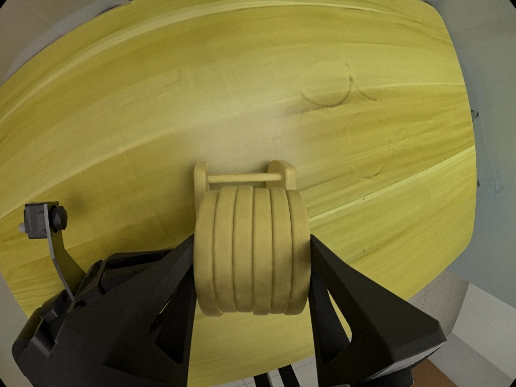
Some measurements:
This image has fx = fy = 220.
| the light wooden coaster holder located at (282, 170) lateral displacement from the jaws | right: 2.3 centimeters |
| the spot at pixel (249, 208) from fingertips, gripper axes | left: 0.1 centimeters; up: 1.7 centimeters; forward: 0.7 centimeters |
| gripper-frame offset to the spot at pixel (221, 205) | left: 1.5 centimeters; up: 1.8 centimeters; forward: 0.9 centimeters |
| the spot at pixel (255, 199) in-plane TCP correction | right: 0.2 centimeters; up: 1.7 centimeters |
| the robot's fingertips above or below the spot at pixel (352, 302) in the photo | above |
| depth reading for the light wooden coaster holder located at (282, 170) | 17.1 centimeters |
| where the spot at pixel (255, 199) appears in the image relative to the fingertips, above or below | above |
